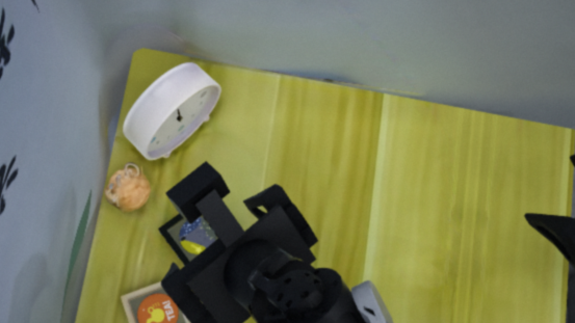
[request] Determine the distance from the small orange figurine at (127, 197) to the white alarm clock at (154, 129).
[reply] 10.1 centimetres.
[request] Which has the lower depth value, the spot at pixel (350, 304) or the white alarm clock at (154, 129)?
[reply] The spot at pixel (350, 304).
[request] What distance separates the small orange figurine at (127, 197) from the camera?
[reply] 87.8 centimetres.
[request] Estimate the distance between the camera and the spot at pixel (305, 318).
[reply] 51.3 centimetres.
